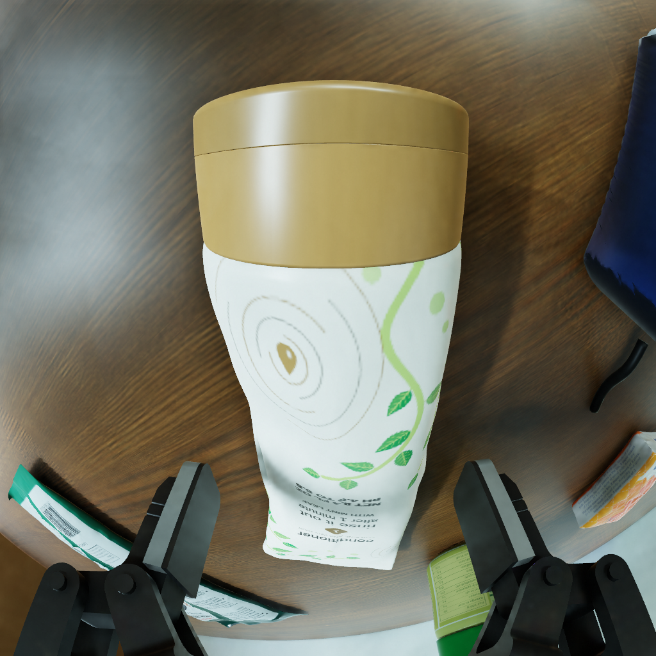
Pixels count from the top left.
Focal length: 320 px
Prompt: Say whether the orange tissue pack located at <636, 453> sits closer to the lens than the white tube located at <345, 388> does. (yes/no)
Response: no

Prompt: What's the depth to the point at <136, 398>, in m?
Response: 0.110 m

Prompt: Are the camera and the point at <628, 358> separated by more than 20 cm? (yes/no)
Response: no

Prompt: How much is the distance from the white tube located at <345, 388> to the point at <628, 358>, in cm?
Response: 11.9 cm

